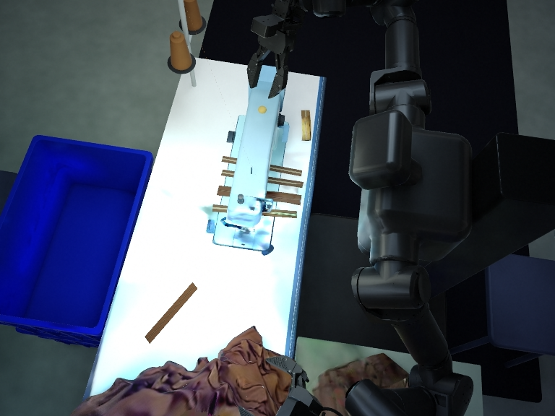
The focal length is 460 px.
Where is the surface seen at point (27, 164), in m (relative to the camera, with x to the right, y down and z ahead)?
(-0.848, -0.149, 1.551)

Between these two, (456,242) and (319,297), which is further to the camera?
(319,297)

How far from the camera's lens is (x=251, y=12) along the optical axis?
2.78 m

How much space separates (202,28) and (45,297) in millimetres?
1127

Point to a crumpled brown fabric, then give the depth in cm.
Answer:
(172,378), 122.0 cm

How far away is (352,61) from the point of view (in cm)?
268.4

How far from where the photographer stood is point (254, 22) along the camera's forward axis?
1.04m

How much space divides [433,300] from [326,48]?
5.341 ft

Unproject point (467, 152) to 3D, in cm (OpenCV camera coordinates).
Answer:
(41.3, -12.0, 98.9)

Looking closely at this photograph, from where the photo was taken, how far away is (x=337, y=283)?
5.975 feet

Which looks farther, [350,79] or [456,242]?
[350,79]

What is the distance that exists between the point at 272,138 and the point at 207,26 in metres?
1.69

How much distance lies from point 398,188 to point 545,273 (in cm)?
113.7

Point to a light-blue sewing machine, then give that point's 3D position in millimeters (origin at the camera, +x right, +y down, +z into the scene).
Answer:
(248, 147), at (-84, -172, 1303)

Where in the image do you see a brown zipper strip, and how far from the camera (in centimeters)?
(287, 199), 147.3 centimeters

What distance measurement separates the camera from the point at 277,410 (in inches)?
46.98

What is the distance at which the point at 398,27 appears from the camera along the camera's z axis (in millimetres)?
1165

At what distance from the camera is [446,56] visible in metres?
2.74

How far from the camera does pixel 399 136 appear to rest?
2.860 ft

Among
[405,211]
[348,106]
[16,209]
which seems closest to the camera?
[405,211]
